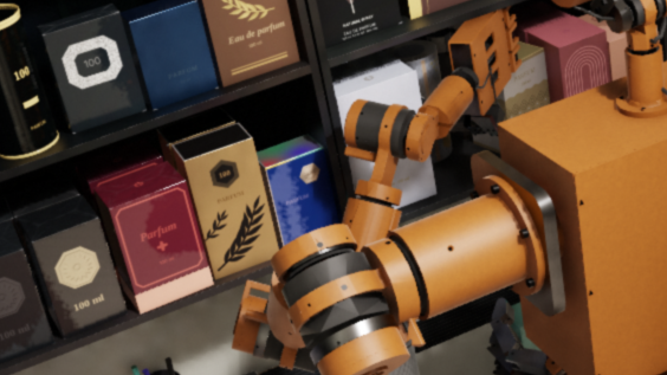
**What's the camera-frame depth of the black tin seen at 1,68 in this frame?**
Depth: 1.63 metres.

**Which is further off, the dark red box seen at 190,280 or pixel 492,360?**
The more distant is pixel 492,360.

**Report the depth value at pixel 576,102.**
Around 1.50 metres.

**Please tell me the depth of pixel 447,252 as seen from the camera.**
It's 1.38 metres away.

